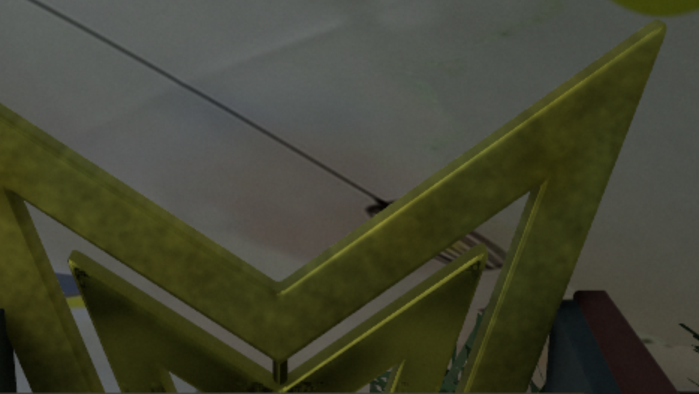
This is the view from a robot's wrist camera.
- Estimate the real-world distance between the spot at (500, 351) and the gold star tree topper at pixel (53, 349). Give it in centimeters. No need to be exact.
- 6 centimeters.
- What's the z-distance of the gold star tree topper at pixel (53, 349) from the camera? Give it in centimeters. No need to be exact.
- 17 centimeters.
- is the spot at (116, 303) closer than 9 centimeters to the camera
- No.
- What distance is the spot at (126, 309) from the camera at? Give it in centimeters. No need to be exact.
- 17 centimeters.
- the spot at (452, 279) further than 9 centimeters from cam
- Yes.
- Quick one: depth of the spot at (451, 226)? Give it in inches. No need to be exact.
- 7 inches.
